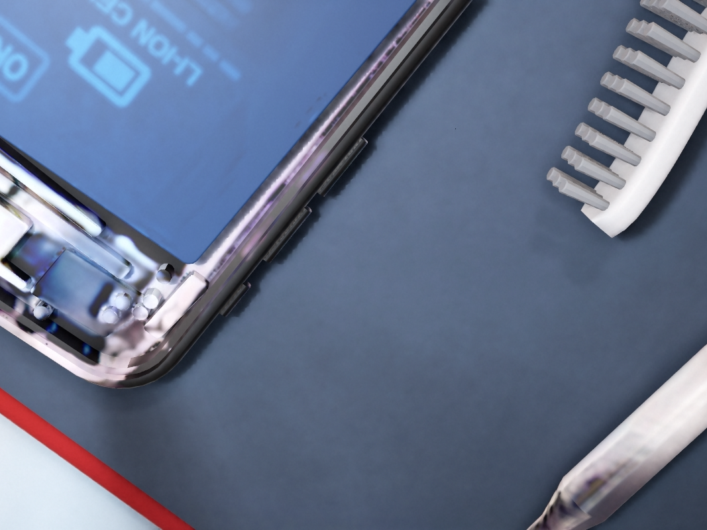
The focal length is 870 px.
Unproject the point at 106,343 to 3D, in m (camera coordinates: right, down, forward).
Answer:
(-0.039, 0.012, 0.135)

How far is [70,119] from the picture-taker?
11.9cm

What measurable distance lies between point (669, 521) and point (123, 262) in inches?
3.99

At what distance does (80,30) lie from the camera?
11.5cm

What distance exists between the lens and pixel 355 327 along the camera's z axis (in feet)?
0.450

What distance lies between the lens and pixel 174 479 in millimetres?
145

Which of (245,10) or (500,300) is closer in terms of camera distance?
(245,10)

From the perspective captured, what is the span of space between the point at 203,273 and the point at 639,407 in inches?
2.82

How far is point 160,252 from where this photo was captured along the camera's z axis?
0.130 m

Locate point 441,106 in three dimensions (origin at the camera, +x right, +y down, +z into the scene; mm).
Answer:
(13, -23, 126)

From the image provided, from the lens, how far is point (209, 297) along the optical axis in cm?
12.9

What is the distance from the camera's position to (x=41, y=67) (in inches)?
4.60

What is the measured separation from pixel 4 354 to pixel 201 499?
4.0 cm

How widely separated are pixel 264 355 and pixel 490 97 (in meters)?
0.053

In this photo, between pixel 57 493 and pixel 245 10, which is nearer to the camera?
pixel 245 10

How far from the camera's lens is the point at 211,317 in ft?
0.424
